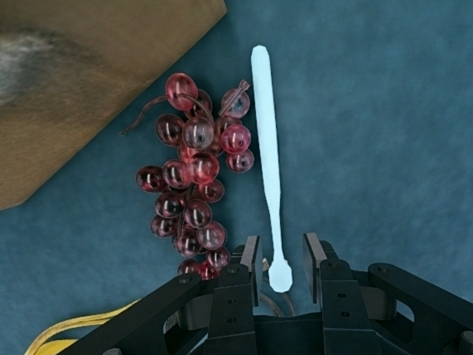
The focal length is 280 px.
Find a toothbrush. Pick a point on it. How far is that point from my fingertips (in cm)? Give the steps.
Where the fingertips would meet: pixel (282, 256), depth: about 15.4 cm
Toothbrush: pixel (261, 72), depth: about 19.8 cm
Ahead = object depth - fingertip depth = 19.8 - 15.4 = 4.4 cm
Right of the fingertips: about -1.4 cm
Down from the fingertips: about -12.3 cm
Straight-line distance = sqrt(ahead^2 + right^2 + down^2) = sqrt(4.4^2 + (-1.4)^2 + (-12.3)^2) = 13.1 cm
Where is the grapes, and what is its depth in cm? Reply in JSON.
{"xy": [175, 206], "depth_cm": 17.9}
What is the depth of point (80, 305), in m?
0.259
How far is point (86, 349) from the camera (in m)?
0.076
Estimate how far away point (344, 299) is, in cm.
8.3
